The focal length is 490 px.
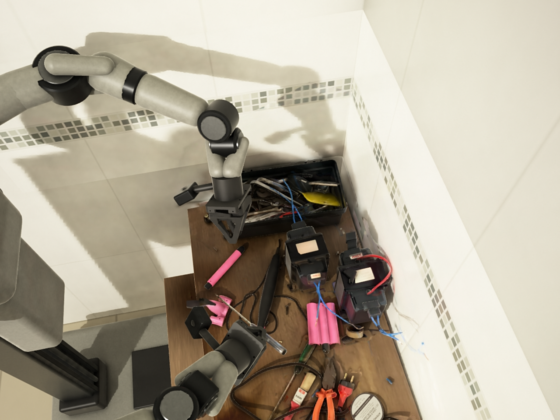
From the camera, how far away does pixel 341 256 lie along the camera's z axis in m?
1.195

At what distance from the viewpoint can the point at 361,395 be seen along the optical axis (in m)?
1.141

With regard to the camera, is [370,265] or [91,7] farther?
[370,265]

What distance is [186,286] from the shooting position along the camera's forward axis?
1.395 metres

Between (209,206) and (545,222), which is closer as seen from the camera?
(545,222)

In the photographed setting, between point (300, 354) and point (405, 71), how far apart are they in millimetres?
706

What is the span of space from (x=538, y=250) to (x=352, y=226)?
0.826 metres

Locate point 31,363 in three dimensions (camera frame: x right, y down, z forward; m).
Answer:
(-0.634, 0.392, 1.255)

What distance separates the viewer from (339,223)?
138.8 centimetres

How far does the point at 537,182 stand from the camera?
539mm

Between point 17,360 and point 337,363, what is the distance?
79.0 centimetres

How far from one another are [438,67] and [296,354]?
0.758m

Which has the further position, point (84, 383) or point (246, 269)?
point (84, 383)

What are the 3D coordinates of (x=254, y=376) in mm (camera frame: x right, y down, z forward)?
(-59, 390, 1155)

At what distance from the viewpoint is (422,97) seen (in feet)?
2.621

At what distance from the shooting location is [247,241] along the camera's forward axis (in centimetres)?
136.5

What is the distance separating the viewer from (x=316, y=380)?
1.163 metres
